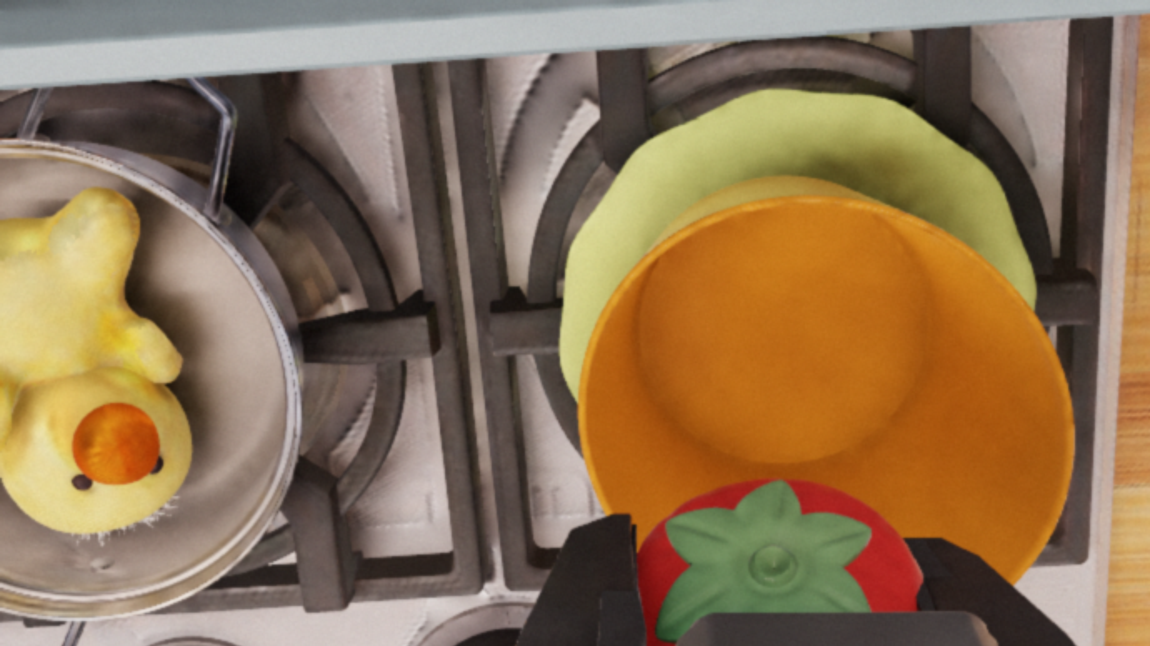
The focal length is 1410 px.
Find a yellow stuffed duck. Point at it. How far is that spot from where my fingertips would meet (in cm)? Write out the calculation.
Where the fingertips would meet: at (768, 608), depth ~ 19.6 cm
Yellow stuffed duck: at (110, 362), depth ~ 27.7 cm
Ahead = object depth - fingertip depth = 27.7 - 19.6 = 8.1 cm
Right of the fingertips ~ -12.2 cm
Down from the fingertips ~ -3.4 cm
Distance = sqrt(ahead**2 + right**2 + down**2) = sqrt(8.1**2 + (-12.2)**2 + (-3.4)**2) = 15.0 cm
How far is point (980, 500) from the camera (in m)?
0.25
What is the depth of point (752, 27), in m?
0.15
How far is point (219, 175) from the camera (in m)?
0.26
